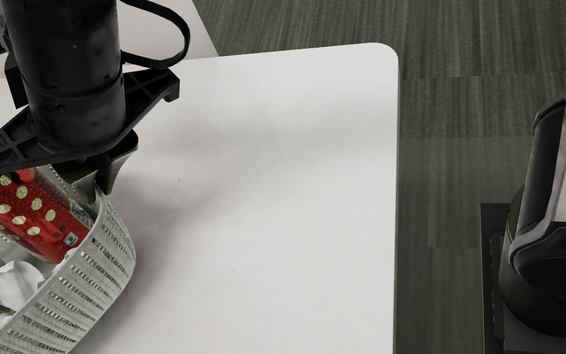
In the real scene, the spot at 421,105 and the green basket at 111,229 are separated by 1.177 m, point to point.
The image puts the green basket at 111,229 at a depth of 0.417 m.
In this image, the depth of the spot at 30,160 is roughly 0.335 m.
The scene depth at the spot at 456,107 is 1.431 m.
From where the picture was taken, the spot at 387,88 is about 0.558 m away.
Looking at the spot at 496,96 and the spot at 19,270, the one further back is the spot at 496,96.
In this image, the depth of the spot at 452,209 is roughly 1.281 m.
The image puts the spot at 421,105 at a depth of 1.461 m.
